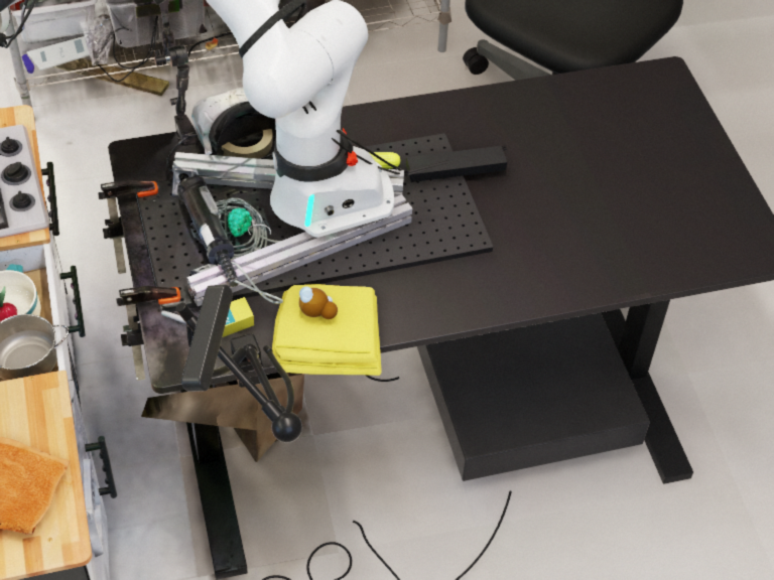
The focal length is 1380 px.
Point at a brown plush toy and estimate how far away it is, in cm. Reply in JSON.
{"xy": [318, 303], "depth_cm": 236.1}
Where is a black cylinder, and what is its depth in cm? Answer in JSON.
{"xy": [200, 210], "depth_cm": 248.1}
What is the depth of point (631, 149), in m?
2.717
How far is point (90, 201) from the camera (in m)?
3.555
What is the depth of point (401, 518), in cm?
299.7
